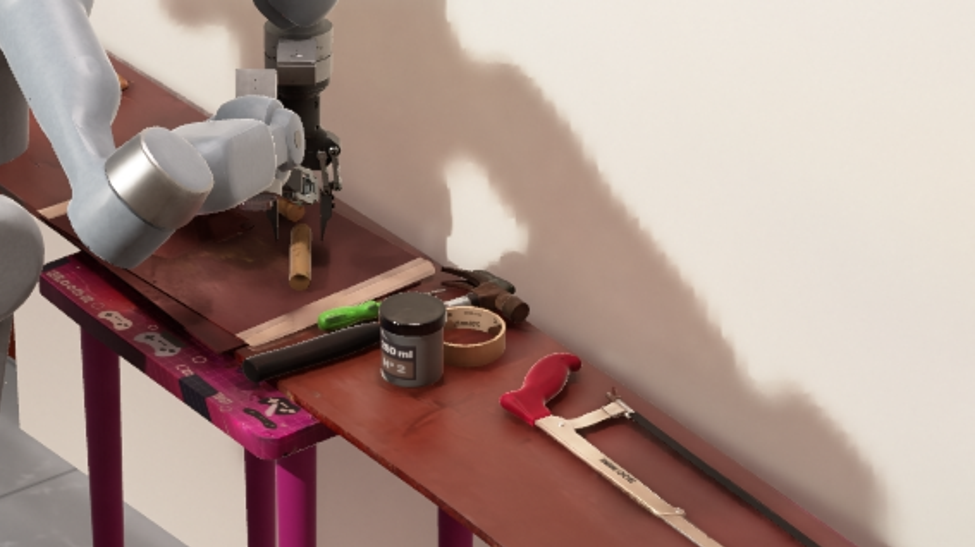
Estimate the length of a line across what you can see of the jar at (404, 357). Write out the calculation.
Physical size: about 6.5 cm
Edge pixels: (382, 357), (443, 357)
Size in pixels = 443 - 382 = 61 px
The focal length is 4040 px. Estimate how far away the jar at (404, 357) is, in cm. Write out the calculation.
Distance = focal length * physical size / size in pixels = 4040 * 6.5 / 61 = 430.5 cm
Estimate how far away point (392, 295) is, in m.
4.461
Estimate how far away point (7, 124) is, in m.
4.185
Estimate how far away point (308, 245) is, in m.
4.506
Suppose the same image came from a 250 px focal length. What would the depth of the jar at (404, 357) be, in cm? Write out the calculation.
Distance = focal length * physical size / size in pixels = 250 * 6.5 / 61 = 26.6 cm
